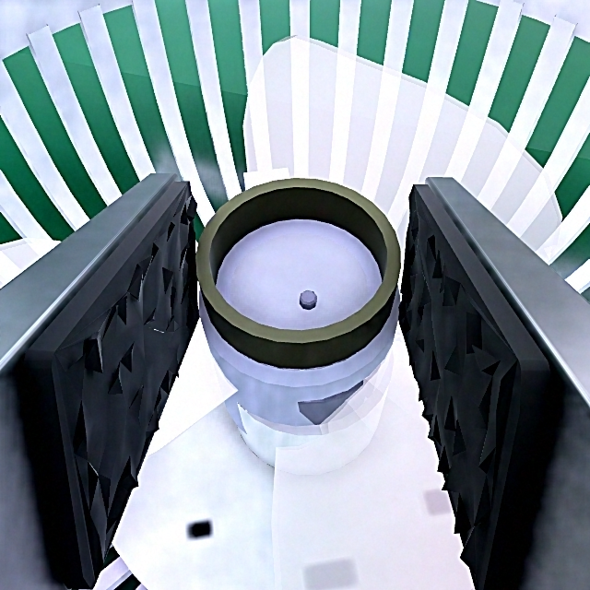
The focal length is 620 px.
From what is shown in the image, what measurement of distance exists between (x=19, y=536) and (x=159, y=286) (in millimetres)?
33

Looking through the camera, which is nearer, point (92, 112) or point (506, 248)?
point (506, 248)

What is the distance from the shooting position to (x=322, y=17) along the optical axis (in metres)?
0.21

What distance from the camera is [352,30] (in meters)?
0.14

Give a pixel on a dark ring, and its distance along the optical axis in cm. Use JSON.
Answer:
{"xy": [322, 194], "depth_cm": 9.4}

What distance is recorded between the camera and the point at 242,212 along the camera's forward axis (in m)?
0.09

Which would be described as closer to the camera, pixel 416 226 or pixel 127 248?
pixel 127 248

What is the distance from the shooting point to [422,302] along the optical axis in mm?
74

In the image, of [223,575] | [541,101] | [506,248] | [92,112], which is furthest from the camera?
[92,112]

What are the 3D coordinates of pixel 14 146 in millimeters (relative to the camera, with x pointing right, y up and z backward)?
(-78, 42, -173)

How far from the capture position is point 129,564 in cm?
10.8

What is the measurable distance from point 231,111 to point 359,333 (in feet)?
0.38

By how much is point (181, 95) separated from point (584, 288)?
12.2cm

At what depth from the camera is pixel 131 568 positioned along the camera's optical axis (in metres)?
0.11

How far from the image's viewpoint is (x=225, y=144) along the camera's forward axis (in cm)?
15.5

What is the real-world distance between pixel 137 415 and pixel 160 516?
5.8 centimetres

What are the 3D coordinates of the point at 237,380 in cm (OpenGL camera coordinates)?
(-0.8, -1.3, -9.1)

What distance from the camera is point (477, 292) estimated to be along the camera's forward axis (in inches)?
2.07
